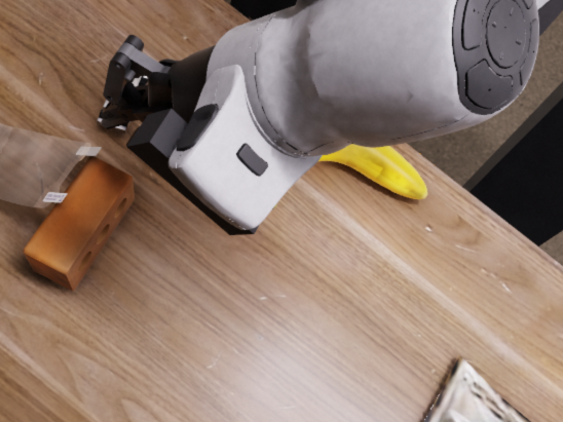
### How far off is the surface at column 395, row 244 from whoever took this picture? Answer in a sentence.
The depth of the surface at column 395, row 244 is 69.1 centimeters.

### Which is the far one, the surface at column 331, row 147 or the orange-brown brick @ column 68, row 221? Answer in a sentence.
Comparing the orange-brown brick @ column 68, row 221 and the surface at column 331, row 147, the more distant object is the orange-brown brick @ column 68, row 221.

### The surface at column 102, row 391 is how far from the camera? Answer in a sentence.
The camera is separated from the surface at column 102, row 391 by 60.5 centimeters.

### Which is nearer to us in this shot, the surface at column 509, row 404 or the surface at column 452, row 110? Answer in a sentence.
Looking at the surface at column 509, row 404 and the surface at column 452, row 110, what sits nearer the lens is the surface at column 452, row 110.

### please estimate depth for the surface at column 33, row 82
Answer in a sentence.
Measured from the camera, the surface at column 33, row 82 is 69.7 centimeters away.

